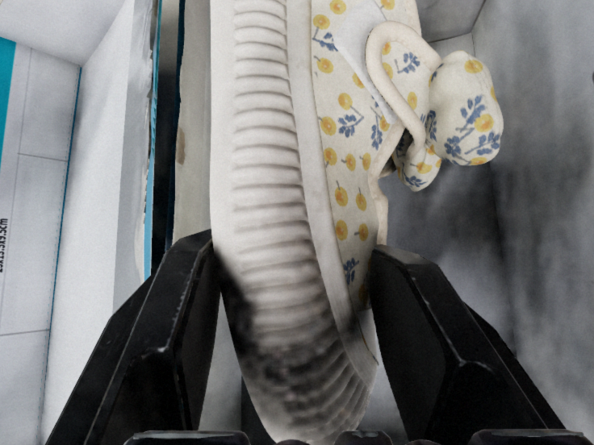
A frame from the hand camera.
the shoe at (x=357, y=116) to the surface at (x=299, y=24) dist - 2.8 cm.
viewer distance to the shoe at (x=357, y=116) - 9.7 cm.
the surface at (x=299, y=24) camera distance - 9.5 cm.
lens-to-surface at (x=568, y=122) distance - 12.7 cm.
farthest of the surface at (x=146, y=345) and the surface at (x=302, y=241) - The surface at (x=302, y=241).
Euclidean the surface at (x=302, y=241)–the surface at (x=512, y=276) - 13.9 cm.
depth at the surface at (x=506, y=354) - 6.7 cm.
